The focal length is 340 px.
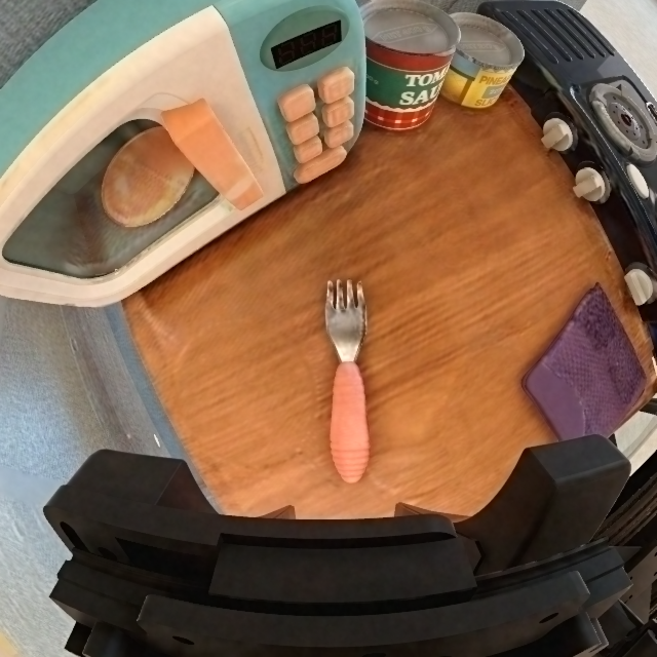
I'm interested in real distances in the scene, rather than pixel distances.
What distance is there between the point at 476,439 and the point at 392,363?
84 millimetres

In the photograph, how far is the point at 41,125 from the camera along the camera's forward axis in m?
0.075

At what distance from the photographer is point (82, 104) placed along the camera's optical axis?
0.075 m

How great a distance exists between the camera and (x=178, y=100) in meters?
0.098

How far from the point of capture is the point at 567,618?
0.077 ft

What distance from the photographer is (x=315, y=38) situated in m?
0.097

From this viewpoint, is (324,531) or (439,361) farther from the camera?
(439,361)

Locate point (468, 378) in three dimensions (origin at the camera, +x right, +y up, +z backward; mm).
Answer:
(96, -34, -217)

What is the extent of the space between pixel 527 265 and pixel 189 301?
0.246 metres

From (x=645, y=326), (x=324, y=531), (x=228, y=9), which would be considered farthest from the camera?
(x=645, y=326)

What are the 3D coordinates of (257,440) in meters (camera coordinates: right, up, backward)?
(-0.049, -0.077, -0.222)

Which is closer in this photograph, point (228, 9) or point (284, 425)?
point (228, 9)

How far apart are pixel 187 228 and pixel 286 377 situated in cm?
11.8

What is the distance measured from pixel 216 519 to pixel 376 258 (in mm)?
204

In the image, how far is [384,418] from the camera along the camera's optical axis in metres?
0.219

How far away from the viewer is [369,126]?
0.738ft

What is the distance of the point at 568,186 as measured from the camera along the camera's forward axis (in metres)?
0.218
